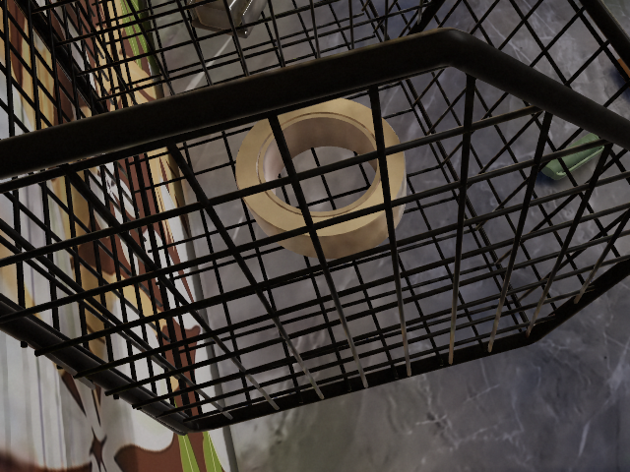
Input: Given 5cm, is the black wire basket at <269, 95> nearer the camera than that?
Output: no
Input: Work out whether the point at <193, 454> or the point at <430, 215> is the more distant one.
Output: point at <430, 215>
Input: Give me the depth of the point at <386, 139>. [centimetres]
Output: 20.6
